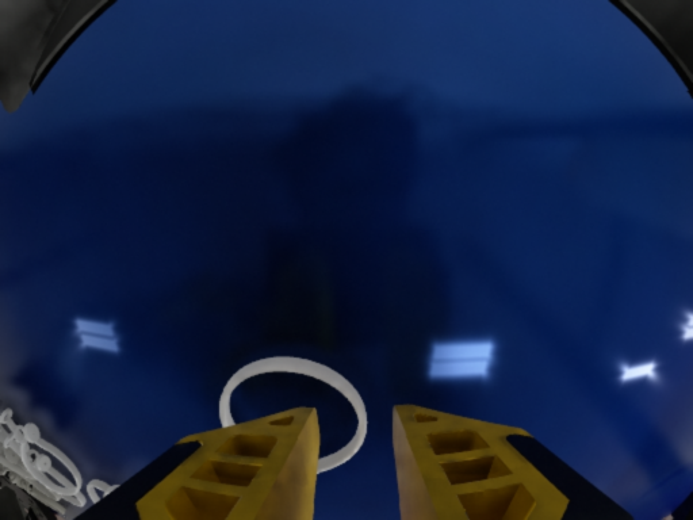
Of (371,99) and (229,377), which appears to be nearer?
(371,99)

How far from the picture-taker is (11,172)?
76 millimetres

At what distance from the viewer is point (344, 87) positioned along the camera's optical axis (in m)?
0.070

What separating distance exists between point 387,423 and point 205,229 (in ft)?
0.263

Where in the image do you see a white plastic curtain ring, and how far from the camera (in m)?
(33, 434), 0.113 m

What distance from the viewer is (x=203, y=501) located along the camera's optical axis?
0.044 meters

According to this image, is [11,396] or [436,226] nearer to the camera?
[436,226]

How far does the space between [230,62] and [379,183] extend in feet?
0.154

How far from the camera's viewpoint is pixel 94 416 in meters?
0.108

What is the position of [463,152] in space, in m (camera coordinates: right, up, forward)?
(0.028, 0.025, 0.074)

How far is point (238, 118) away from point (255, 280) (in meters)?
0.041

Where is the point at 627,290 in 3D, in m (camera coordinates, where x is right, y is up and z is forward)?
(0.092, -0.010, 0.083)

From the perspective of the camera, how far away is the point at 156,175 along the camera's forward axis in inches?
3.03

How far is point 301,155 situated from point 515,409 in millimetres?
104

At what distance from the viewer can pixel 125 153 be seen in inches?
2.95

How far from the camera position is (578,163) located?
7.3cm

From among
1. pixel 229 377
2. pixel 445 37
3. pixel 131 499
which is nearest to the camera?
pixel 131 499

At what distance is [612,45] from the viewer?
61 mm
